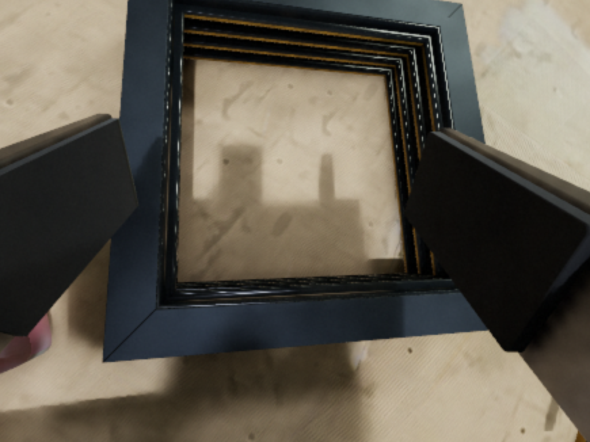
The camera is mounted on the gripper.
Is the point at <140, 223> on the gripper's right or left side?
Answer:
left
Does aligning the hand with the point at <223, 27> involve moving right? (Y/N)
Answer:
N
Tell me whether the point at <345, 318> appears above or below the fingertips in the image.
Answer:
The point at <345, 318> appears below the fingertips in the image.
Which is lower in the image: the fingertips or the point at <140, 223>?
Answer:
In the image, the point at <140, 223> appears lower than the fingertips.
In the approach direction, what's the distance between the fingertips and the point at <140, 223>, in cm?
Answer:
That'd be 2.9 cm.
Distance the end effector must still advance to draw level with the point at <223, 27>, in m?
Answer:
About 0.130 m, forward only.
